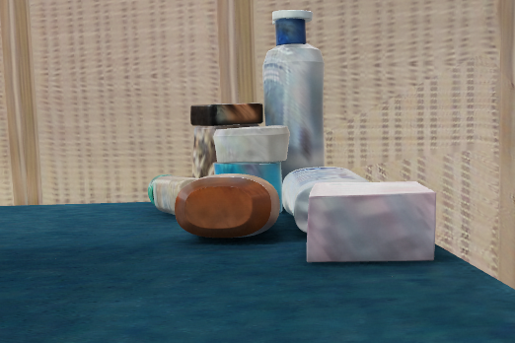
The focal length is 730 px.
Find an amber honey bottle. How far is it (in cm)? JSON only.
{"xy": [229, 206], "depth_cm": 48.6}
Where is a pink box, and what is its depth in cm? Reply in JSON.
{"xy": [342, 215], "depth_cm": 40.6}
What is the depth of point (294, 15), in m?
0.713
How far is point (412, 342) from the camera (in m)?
0.251
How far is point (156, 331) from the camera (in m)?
0.274
